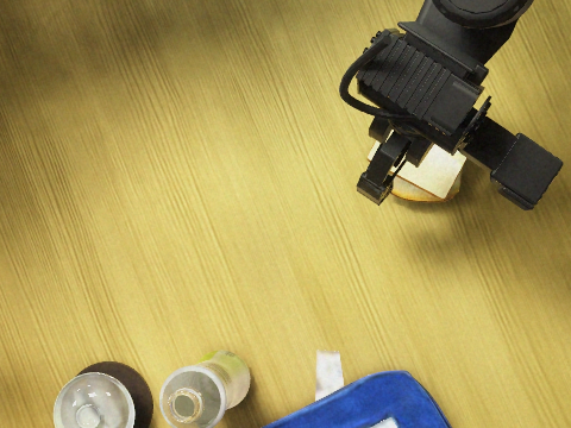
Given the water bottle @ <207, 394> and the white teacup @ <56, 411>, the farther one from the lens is the white teacup.
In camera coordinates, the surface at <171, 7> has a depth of 106.6 centimetres.
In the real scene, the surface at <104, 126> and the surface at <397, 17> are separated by 35.4 centimetres, point to point.
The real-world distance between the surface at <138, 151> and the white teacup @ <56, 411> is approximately 29.8 centimetres.
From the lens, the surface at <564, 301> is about 100.5 centimetres away.
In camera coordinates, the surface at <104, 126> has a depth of 106.6 centimetres.
